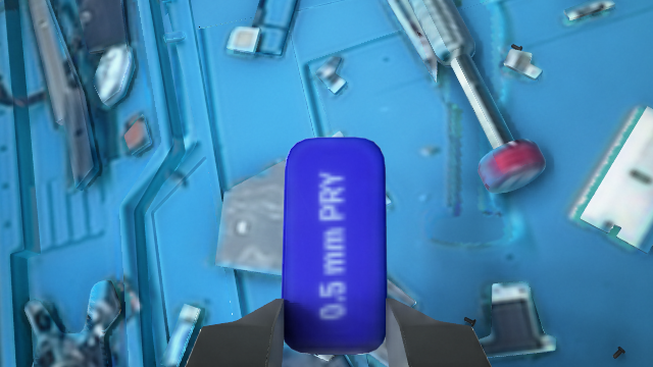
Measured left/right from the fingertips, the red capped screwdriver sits 5 centimeters right.
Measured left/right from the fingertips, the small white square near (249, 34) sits 3 centimeters left.
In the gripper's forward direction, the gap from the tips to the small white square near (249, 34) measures 11 centimeters.
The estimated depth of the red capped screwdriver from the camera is 21 centimeters.
